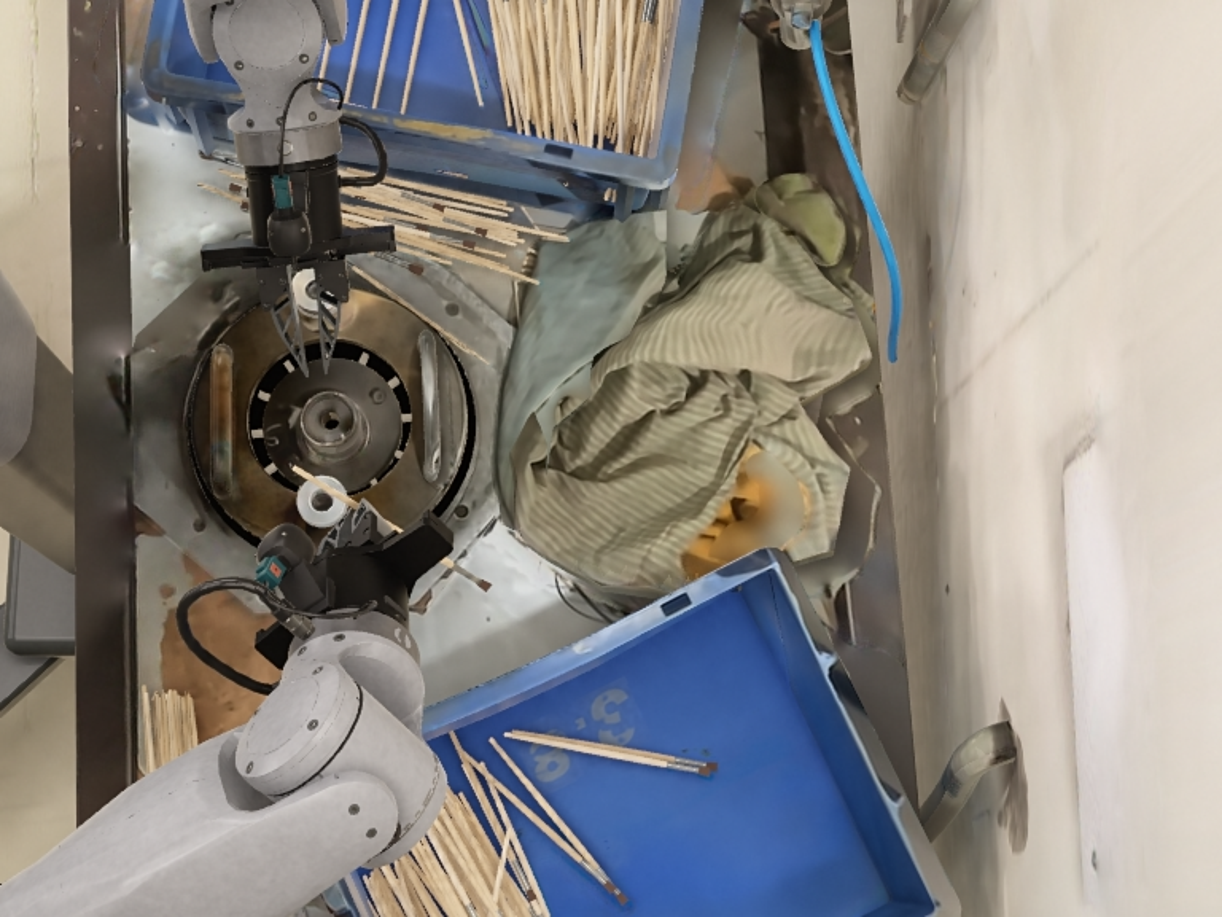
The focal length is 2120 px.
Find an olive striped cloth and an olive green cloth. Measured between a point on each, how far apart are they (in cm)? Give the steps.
Olive striped cloth: at (707, 409), depth ≈ 168.8 cm
Olive green cloth: at (799, 215), depth ≈ 175.1 cm
Offset across the image ≈ 18.0 cm
Depth offset = 175.1 - 168.8 = 6.3 cm
Total distance = sqrt(offset across the image^2 + depth offset^2) = sqrt(18.0^2 + 6.3^2) = 19.1 cm
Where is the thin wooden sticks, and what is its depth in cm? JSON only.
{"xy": [465, 844], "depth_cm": 163.3}
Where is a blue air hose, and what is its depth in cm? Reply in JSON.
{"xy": [845, 147], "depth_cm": 164.8}
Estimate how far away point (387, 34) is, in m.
1.779
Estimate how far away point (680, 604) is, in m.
1.573
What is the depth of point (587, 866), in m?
1.632
